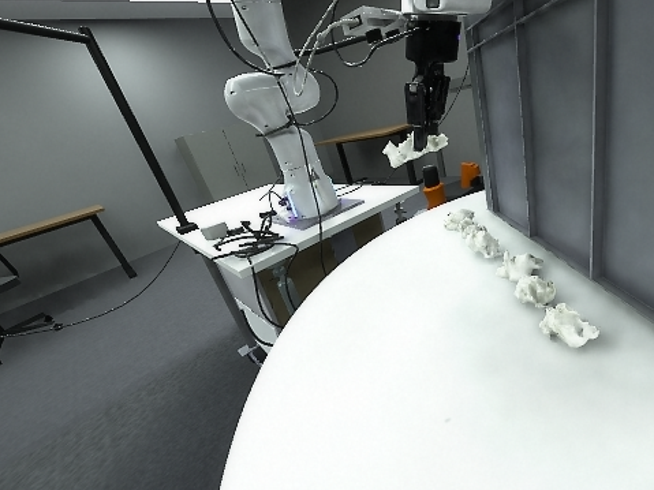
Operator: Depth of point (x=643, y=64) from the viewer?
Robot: 22.8 cm, roughly.
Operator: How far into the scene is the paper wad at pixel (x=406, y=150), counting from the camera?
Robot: About 50.0 cm from the camera.
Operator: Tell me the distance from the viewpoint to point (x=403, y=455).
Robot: 27.5 cm.
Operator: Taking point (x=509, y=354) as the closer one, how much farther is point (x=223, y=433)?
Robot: 107.3 cm, approximately.
